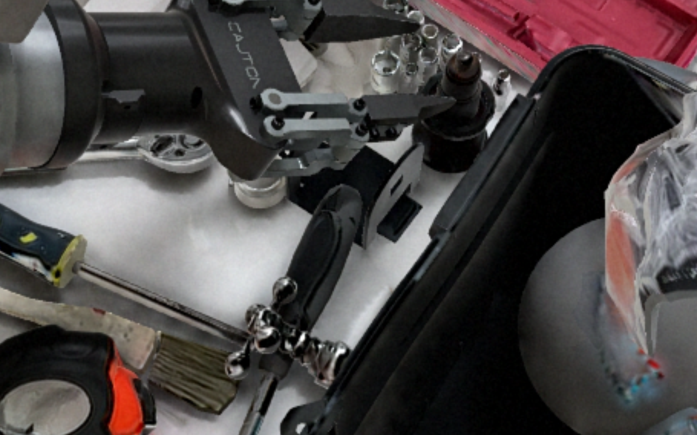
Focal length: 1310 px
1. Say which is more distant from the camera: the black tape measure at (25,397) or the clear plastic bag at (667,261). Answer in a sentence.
Of the black tape measure at (25,397) and the clear plastic bag at (667,261), the one with the larger depth is the black tape measure.
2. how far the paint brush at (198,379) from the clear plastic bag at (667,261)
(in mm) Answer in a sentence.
The distance of the paint brush at (198,379) from the clear plastic bag at (667,261) is about 252mm.
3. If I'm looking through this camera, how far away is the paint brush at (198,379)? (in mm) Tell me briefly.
The depth of the paint brush at (198,379) is 637mm.
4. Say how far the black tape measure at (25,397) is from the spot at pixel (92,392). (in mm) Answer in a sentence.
The 3D distance between the black tape measure at (25,397) and the spot at pixel (92,392) comes to 31mm.
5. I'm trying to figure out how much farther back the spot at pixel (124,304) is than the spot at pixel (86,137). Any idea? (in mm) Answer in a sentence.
Compared with the spot at pixel (86,137), the spot at pixel (124,304) is farther from the lens by 178mm.
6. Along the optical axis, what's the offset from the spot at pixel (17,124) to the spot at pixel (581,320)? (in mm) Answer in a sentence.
Compared with the spot at pixel (17,124), the spot at pixel (581,320) is farther from the lens by 82mm.
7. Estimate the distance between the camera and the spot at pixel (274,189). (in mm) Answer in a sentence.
By my estimate, the spot at pixel (274,189) is 669mm from the camera.
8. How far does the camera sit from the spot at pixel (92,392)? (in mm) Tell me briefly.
The scene depth at the spot at pixel (92,392) is 594mm.
